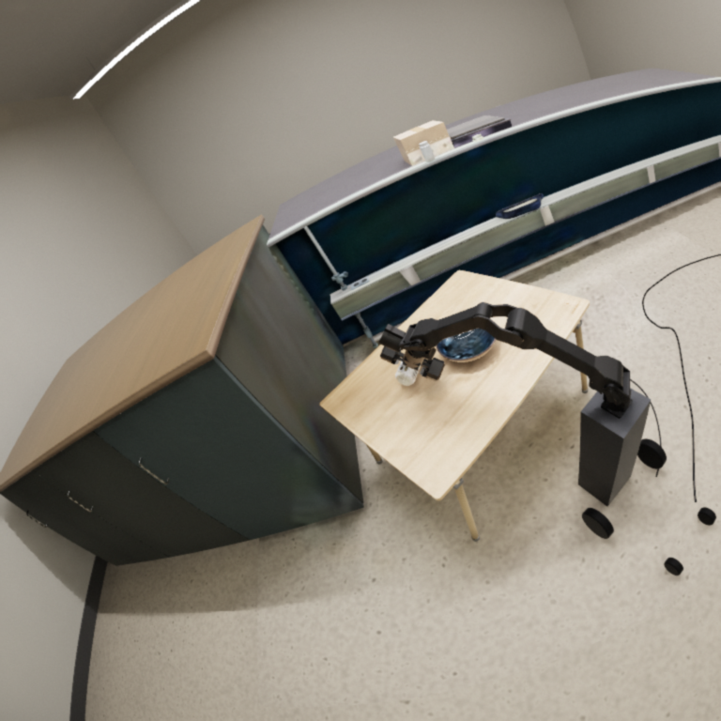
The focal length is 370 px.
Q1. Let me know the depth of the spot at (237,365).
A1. 1.02 m

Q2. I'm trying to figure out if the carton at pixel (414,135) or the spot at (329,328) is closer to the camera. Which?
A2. The carton at pixel (414,135)

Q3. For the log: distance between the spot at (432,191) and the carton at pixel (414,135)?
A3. 0.29 m

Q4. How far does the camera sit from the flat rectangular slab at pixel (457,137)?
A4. 1.55 m

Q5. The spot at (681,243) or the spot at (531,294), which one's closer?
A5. The spot at (531,294)

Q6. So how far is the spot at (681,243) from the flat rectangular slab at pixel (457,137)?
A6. 1.46 m

